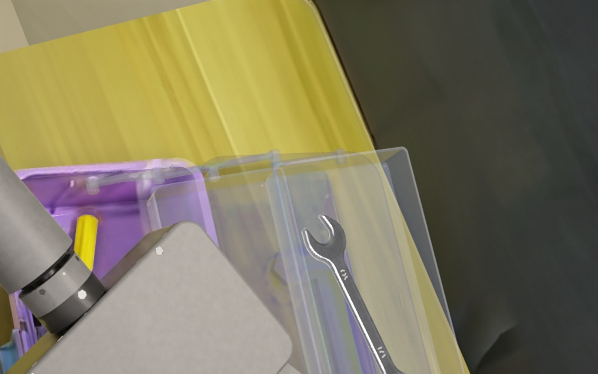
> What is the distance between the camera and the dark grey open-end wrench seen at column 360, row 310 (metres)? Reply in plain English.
The distance from the camera to the dark grey open-end wrench seen at column 360, row 310 comes out to 0.988 meters.
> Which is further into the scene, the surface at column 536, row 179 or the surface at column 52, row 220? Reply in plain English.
Between the surface at column 536, row 179 and the surface at column 52, row 220, the one lying at greater depth is the surface at column 536, row 179.
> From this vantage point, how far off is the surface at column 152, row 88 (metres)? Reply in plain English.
The range from the camera to the surface at column 152, row 88 is 1.079 meters.
